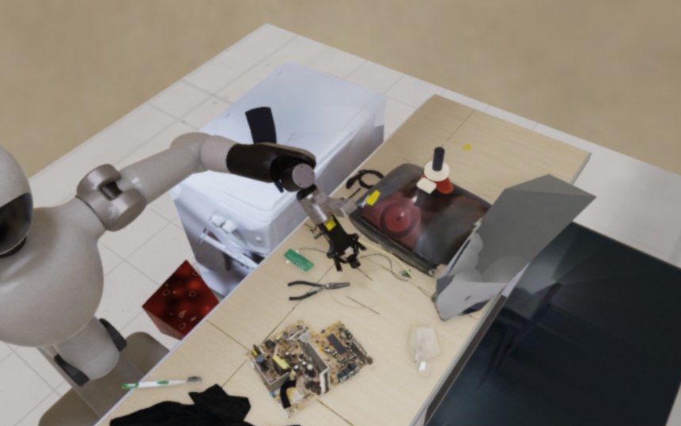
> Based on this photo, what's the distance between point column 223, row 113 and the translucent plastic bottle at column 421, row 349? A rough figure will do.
4 ft
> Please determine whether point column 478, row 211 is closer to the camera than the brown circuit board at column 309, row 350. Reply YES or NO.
NO
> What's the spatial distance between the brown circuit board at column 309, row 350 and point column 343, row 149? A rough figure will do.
3 ft
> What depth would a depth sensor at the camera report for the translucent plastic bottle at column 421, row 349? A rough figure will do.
4 ft
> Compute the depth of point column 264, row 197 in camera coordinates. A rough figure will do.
6 ft
